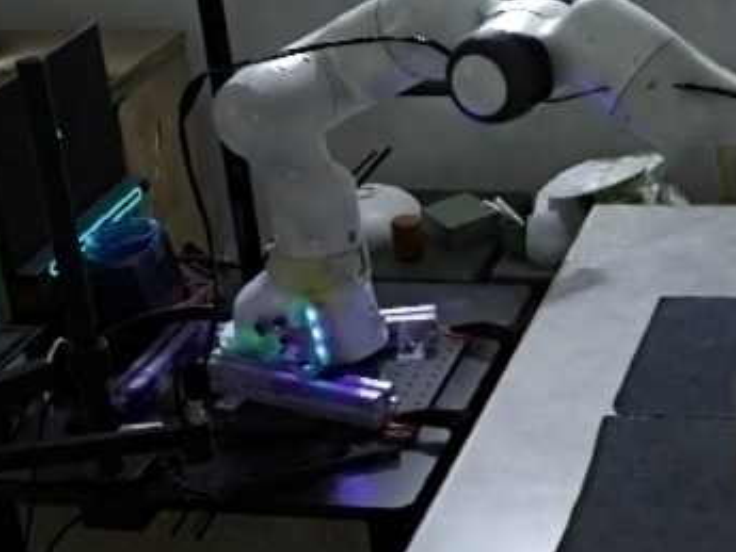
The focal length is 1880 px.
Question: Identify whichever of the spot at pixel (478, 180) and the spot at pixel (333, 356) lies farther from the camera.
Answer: Looks like the spot at pixel (478, 180).

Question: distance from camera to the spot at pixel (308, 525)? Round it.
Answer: The depth is 12 ft.

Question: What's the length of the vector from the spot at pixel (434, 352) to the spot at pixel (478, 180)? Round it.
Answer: It comes to 5 ft.

